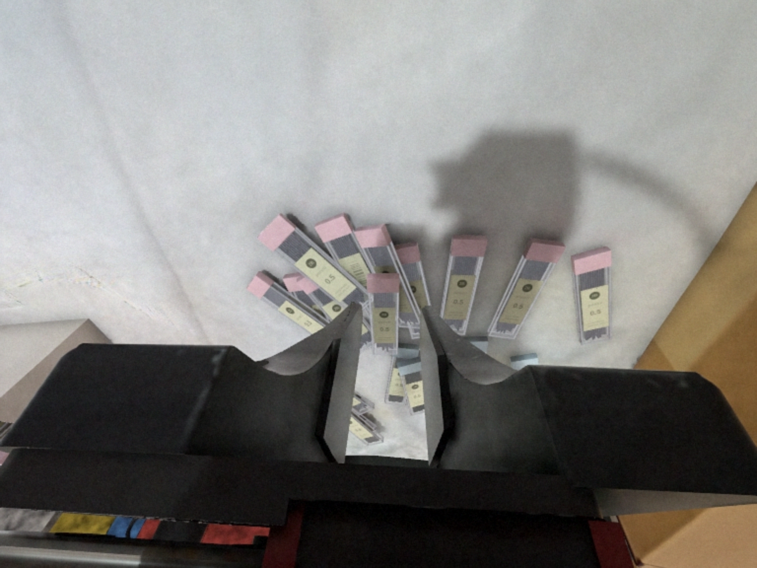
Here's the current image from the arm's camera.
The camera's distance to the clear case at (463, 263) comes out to 0.180 metres.
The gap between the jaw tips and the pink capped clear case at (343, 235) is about 0.051 metres.
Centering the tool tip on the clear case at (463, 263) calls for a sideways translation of 0.041 metres right.
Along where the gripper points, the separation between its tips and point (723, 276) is 0.029 metres.
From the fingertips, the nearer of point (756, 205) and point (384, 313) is point (384, 313).
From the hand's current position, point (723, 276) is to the right.
